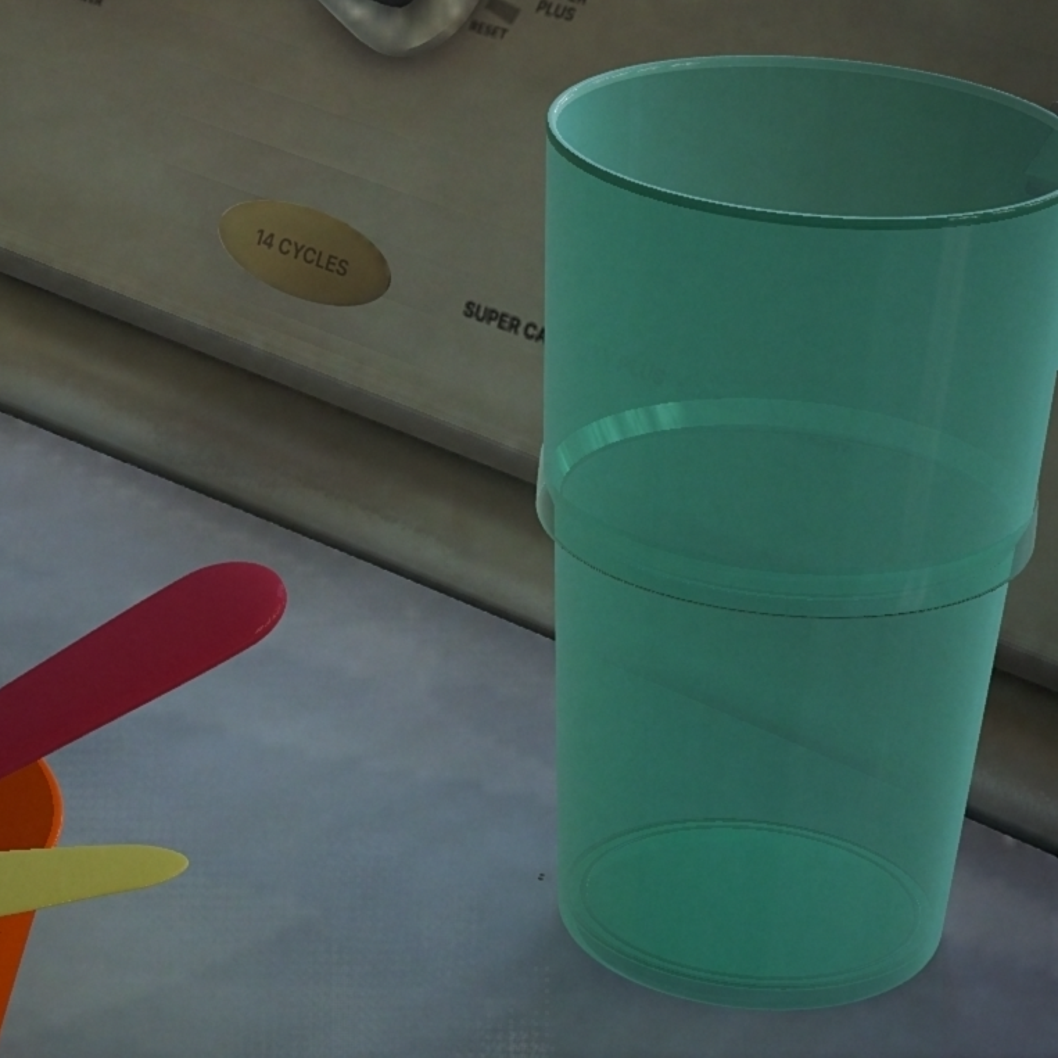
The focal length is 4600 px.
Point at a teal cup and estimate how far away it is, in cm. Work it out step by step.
Position in the image: (746, 774)
Edges: (782, 1010), (806, 57)
Size in pixels = √((806 − 782)² + (1010 − 57)²) = 953 px
Real size ≈ 15.8 cm
Depth = focal length × real size ÷ size in pixels = 4600 × 15.8 ÷ 953 = 76.3 cm
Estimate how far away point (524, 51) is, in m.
0.926
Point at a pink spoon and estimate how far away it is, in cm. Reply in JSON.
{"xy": [150, 645], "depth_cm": 71.2}
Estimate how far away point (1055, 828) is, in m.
0.810
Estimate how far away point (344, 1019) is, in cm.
74.0
